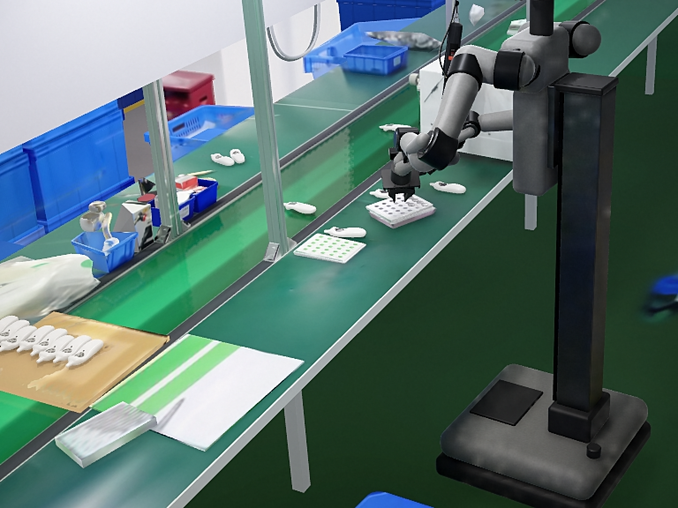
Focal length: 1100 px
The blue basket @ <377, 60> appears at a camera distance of four hundred thirty-five centimetres.
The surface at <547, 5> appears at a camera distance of two hundred seventy centimetres.
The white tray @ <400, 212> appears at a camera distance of three hundred eleven centimetres.
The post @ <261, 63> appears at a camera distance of two hundred seventy-three centimetres.
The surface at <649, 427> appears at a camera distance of three hundred thirty-one centimetres.
